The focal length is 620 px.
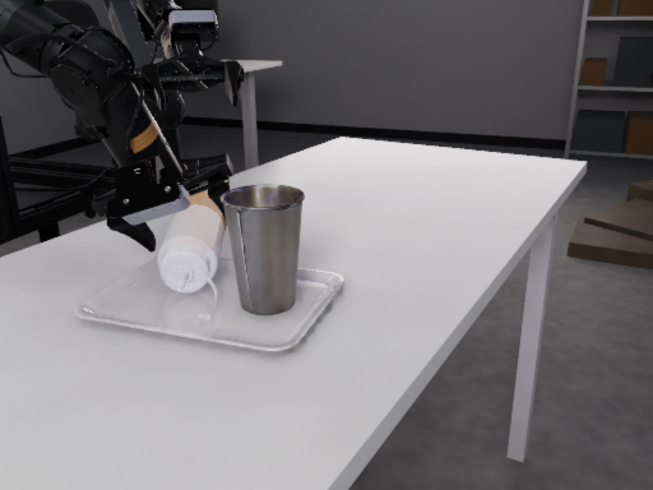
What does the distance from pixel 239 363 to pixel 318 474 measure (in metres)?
0.17

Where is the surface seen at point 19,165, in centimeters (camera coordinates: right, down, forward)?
(-70.8, -18.4, 142.9)

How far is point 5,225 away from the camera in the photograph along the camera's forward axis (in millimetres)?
1028

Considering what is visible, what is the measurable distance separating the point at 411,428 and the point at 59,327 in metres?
1.21

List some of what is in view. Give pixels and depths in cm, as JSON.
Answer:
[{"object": "steel cup", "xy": [269, 267], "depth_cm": 63.1}]

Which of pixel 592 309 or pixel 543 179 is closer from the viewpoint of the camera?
pixel 543 179

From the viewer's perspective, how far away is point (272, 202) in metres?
0.68

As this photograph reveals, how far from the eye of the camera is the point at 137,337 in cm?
62.4

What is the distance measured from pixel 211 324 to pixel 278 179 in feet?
1.98

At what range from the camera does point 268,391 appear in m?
0.53

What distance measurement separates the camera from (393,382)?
54.5cm

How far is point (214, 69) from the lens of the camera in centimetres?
96.9

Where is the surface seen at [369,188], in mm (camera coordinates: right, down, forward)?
(79, -104, 1138)

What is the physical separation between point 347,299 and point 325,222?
272 mm

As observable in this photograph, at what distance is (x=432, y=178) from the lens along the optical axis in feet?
3.95

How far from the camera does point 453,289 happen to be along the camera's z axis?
2.380 ft

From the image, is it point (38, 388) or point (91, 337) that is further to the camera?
point (91, 337)

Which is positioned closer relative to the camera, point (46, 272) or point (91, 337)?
point (91, 337)
